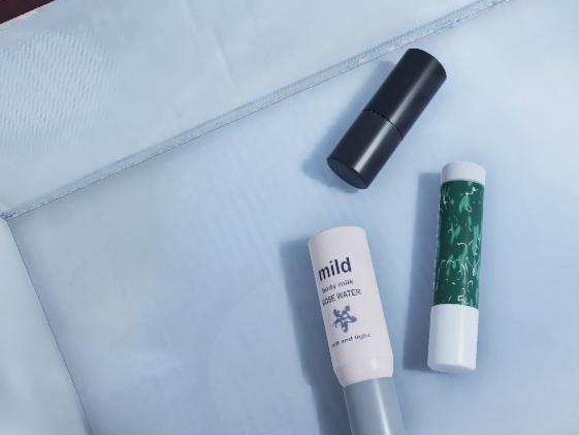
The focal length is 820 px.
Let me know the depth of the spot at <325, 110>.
roughly 30.5 centimetres
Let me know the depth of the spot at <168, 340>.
roughly 28.2 centimetres
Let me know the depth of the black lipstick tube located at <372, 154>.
roughly 27.8 centimetres
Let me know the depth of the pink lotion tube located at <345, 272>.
roughly 26.2 centimetres
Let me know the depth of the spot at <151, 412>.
roughly 27.5 centimetres
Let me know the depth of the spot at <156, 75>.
roughly 26.4 centimetres
